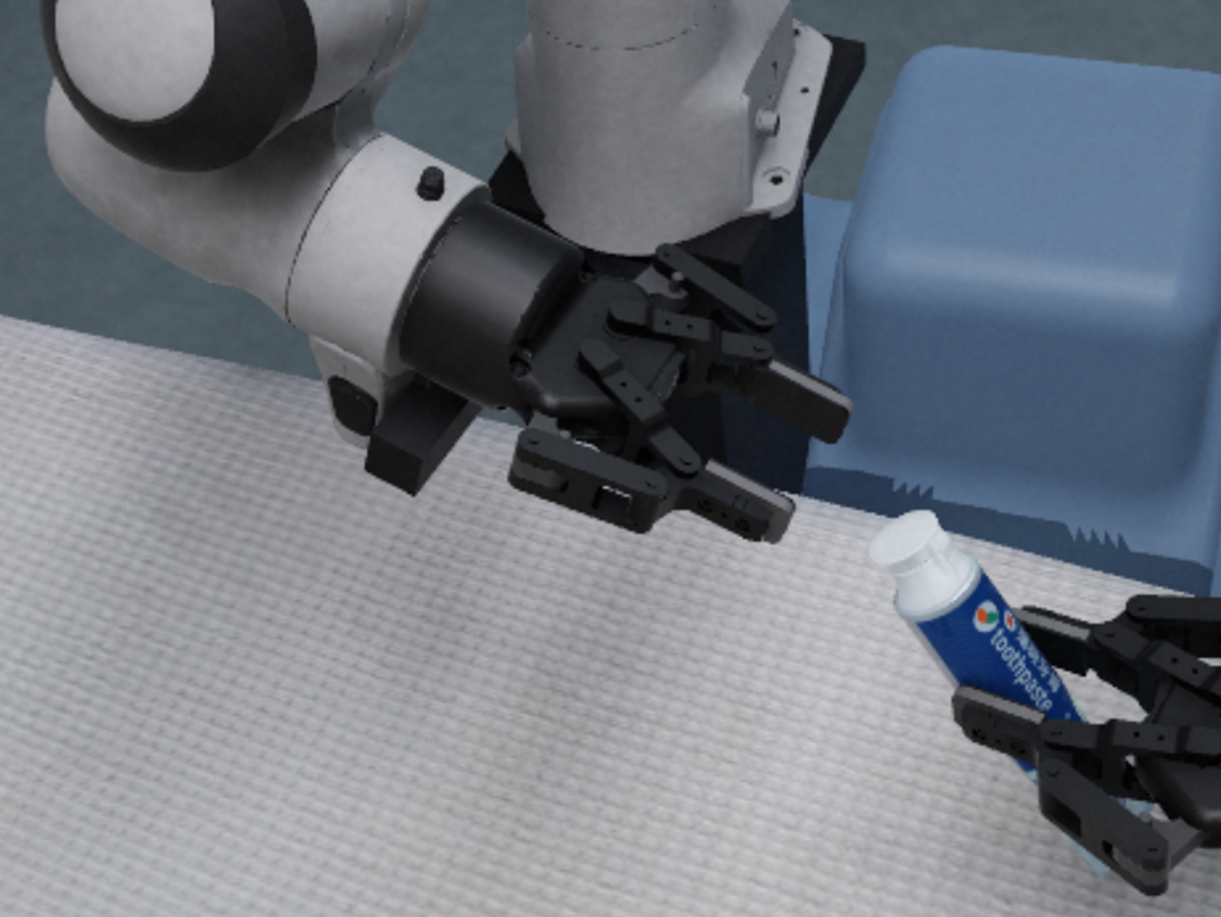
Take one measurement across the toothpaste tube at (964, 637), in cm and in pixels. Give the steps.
Real size ≈ 3.7 cm
Edge pixels: (933, 661), (1009, 606)
Size in the image = √((1009 - 933)² + (661 - 606)²) = 94 px
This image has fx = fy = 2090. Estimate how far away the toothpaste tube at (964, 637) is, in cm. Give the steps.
Distance from the camera = focal length × real size / size in the image = 2090 × 3.7 / 94 = 82.3 cm
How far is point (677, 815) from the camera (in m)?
0.981
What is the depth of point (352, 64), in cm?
79.0
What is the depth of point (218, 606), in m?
1.093
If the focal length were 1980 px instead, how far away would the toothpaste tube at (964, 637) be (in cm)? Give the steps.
Distance from the camera = focal length × real size / size in the image = 1980 × 3.7 / 94 = 77.9 cm
